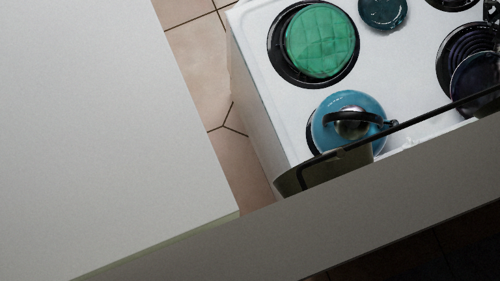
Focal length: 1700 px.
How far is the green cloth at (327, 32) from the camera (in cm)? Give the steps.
Real size: about 19.7 cm
Opposite edges: (295, 65), (345, 14)
Apparent size = sqrt((345 - 295)^2 + (65 - 14)^2) = 71 px
Depth = focal length * real size / apparent size = 1700 * 19.7 / 71 = 471.7 cm
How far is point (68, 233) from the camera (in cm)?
361.6
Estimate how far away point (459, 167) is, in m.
3.176
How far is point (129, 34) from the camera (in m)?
3.704
